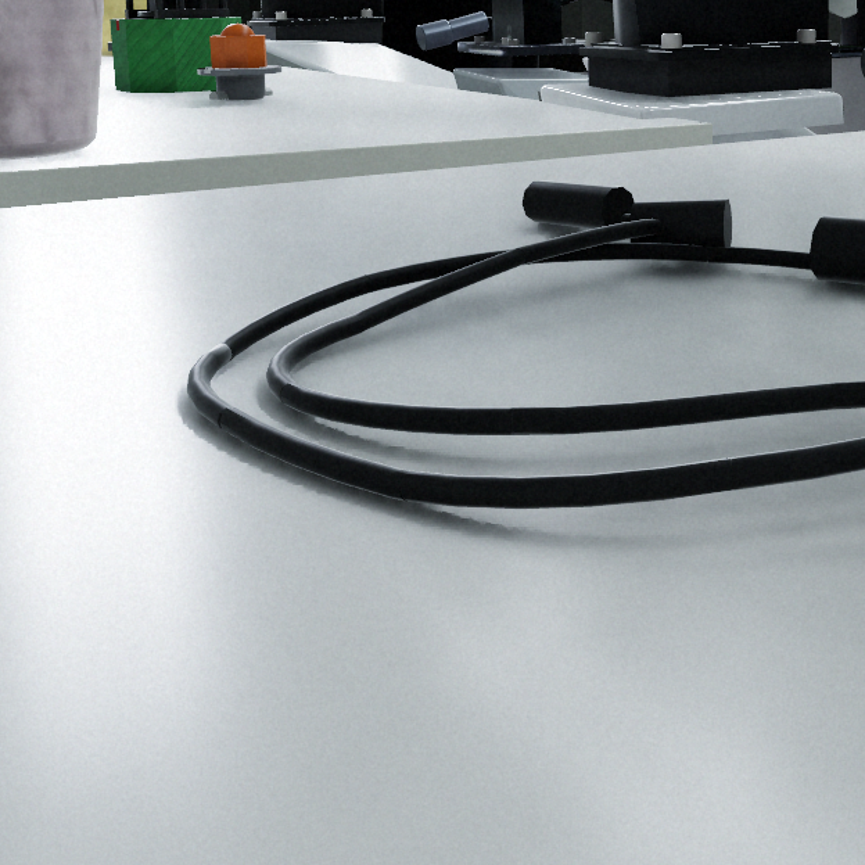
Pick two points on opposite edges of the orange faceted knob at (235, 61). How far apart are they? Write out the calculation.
True size ~ 3.7 cm
Opposite edges: (222, 30), (252, 99)
Apparent size = sqrt((252 - 222)**2 + (99 - 30)**2) = 75 px
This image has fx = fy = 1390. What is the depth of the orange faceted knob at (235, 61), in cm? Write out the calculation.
Distance = focal length * true size / apparent size = 1390 * 3.7 / 75 = 68.6 cm
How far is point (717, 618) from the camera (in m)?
0.117
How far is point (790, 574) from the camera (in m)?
0.126
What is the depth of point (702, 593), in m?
0.122
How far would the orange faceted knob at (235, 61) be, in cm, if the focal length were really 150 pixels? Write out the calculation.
Distance = focal length * true size / apparent size = 150 * 3.7 / 75 = 7.4 cm
